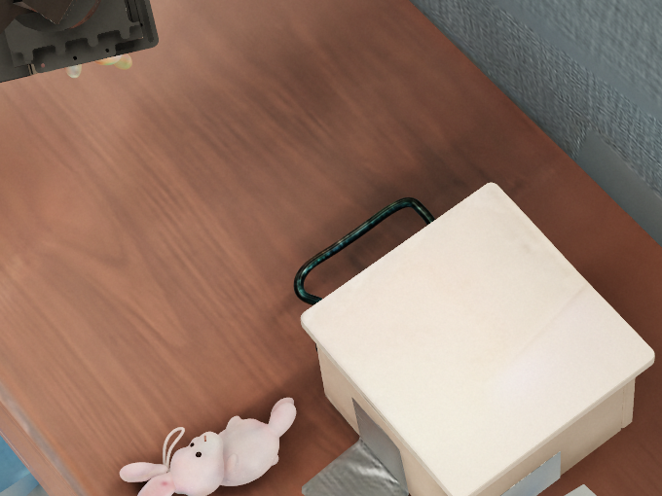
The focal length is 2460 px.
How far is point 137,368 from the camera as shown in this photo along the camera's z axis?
1.58 meters

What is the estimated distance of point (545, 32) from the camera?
1544 millimetres

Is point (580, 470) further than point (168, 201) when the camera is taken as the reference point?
No

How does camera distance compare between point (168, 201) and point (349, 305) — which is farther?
point (168, 201)

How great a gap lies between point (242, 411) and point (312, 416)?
0.04m

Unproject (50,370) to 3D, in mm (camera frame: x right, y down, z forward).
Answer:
(-180, 78, 1587)

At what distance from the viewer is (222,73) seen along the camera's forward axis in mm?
1689

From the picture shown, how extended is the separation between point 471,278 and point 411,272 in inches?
1.44

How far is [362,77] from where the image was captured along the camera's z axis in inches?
66.11

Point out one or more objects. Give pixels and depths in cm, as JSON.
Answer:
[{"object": "drawer", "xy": [309, 298], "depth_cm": 155.1}, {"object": "beige box", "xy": [482, 382], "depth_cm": 144.4}, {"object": "pink rabbit", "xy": [243, 458], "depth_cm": 152.0}]

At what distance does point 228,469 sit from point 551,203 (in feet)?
0.93

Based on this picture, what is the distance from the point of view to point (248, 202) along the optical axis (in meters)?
1.64

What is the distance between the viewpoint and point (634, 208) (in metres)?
1.60

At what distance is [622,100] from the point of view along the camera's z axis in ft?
4.95

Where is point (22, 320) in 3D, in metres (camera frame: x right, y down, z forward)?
(-0.200, 0.047, 1.606)

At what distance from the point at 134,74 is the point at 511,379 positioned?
0.40 meters

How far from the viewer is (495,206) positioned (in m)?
1.50

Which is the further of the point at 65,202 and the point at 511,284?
the point at 65,202
